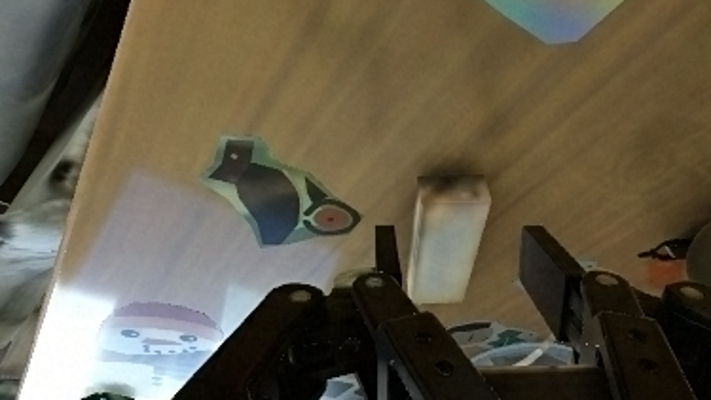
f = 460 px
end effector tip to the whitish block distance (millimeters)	26
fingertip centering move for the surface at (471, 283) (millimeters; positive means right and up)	(21, -50)
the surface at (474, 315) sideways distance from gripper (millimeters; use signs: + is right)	29
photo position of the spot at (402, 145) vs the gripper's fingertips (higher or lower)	higher
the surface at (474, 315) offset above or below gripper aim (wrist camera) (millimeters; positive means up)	-81
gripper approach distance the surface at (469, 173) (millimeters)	20
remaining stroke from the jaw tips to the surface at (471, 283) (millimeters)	62
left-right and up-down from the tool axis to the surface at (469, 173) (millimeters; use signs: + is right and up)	(8, 22)
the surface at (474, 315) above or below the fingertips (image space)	below
